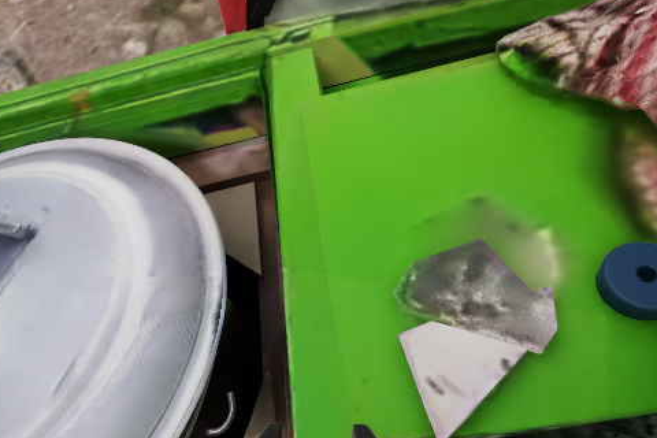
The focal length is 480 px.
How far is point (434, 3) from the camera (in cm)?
33.4
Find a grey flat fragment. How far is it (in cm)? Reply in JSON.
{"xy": [461, 292], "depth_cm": 21.3}
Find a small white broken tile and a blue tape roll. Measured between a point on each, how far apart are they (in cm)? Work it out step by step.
Small white broken tile: pixel (449, 356), depth ≈ 19.8 cm
Blue tape roll: pixel (656, 285), depth ≈ 19.1 cm
Gap across the image ≈ 8.5 cm
Depth gap = 19.8 - 19.1 = 0.7 cm
Straight-line distance = sqrt(gap across the image^2 + depth gap^2) = sqrt(8.5^2 + 0.7^2) = 8.5 cm
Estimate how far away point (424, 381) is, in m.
0.20
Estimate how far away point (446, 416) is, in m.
0.19
